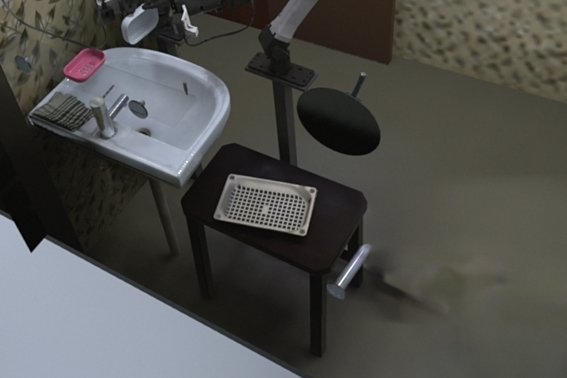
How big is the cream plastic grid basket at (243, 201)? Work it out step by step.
Physical size ≈ 27.6 cm
Edges: (221, 195), (311, 212)
Apparent size = √((311 - 221)² + (212 - 195)²) = 92 px
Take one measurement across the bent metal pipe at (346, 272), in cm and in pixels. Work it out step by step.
Physical size ≈ 16.6 cm
Edges: (333, 295), (364, 243)
Apparent size = √((364 - 333)² + (295 - 243)²) = 61 px
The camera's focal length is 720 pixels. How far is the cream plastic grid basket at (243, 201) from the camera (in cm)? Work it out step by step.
Depth = focal length · physical size / apparent size = 720 · 27.6 / 92 = 216.0 cm
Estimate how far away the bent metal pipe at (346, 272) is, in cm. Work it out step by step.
Depth = focal length · physical size / apparent size = 720 · 16.6 / 61 = 195.9 cm
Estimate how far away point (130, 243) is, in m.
2.758
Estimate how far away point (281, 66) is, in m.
2.107
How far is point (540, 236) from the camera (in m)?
2.514
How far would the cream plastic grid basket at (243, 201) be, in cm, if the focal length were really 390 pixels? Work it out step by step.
Depth = focal length · physical size / apparent size = 390 · 27.6 / 92 = 117.0 cm
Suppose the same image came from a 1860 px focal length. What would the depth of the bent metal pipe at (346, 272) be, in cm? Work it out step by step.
Depth = focal length · physical size / apparent size = 1860 · 16.6 / 61 = 506.2 cm
